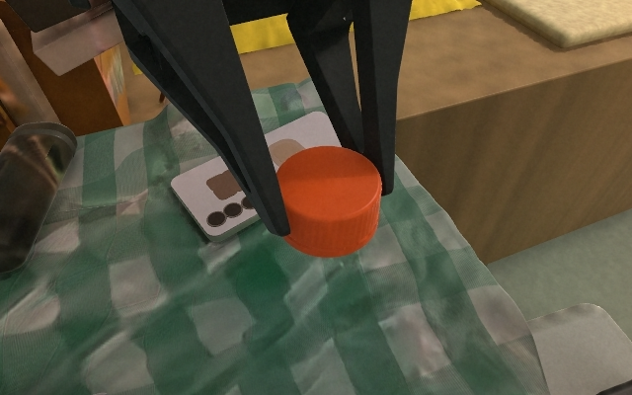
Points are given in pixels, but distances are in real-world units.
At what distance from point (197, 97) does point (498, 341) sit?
9.61 inches

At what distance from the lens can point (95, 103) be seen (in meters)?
0.455

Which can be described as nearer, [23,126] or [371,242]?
[371,242]

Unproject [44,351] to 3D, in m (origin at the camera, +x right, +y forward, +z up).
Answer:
(-0.168, 0.253, -0.095)

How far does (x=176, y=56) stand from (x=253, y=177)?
0.034 metres

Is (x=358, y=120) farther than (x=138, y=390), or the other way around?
(x=138, y=390)

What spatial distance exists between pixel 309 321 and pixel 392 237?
0.301 ft

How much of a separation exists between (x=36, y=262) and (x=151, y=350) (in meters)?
0.120

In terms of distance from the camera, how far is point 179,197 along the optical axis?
1.094ft

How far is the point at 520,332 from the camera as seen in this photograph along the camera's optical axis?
0.263m

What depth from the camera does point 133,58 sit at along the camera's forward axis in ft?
0.434

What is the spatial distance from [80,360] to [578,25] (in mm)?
813

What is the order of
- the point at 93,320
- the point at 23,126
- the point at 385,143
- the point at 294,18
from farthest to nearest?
the point at 23,126
the point at 93,320
the point at 294,18
the point at 385,143

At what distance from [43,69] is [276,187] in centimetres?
42.0

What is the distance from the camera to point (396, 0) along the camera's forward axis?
0.346 ft

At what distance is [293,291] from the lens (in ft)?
0.908

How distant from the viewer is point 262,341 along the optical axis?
0.253m

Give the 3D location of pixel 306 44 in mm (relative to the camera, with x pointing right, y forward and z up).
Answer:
(-3, 147, 55)

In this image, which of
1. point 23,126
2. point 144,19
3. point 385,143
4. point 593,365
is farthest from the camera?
point 593,365

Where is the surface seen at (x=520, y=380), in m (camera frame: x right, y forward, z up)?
(0.120, 0.241, -0.108)

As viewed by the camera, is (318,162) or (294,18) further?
(294,18)

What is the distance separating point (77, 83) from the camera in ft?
1.420

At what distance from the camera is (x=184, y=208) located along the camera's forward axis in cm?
33.5
